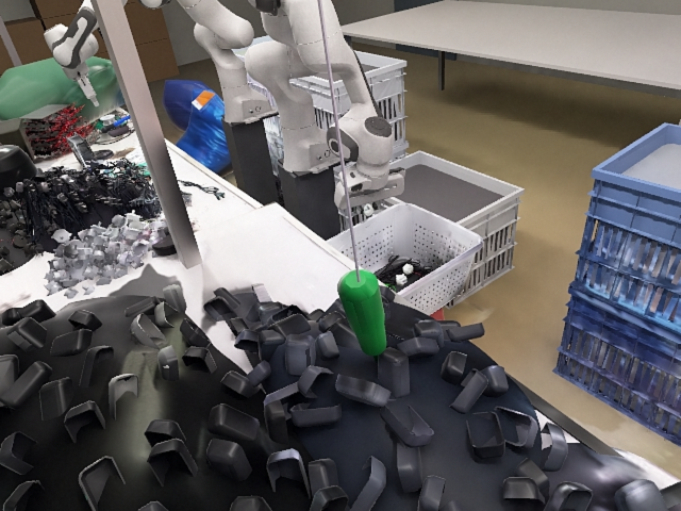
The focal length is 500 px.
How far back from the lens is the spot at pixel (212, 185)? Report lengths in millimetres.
1595
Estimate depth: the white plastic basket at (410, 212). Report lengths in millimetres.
1834
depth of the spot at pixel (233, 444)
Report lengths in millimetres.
650
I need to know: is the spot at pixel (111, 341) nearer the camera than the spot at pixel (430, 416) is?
no
